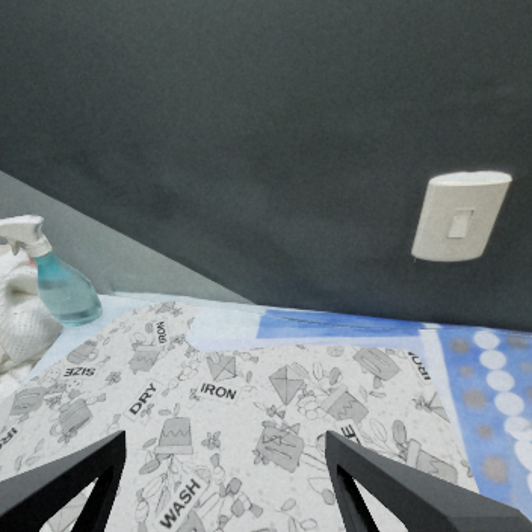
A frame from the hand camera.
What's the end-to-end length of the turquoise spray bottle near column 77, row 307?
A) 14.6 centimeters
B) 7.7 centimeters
A
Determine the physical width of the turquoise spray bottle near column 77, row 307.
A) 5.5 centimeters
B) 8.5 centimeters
B
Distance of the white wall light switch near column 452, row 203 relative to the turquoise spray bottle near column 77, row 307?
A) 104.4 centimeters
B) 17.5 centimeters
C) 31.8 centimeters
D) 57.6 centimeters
D
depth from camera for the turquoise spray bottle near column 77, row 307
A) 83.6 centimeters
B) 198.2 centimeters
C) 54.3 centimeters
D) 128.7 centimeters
C
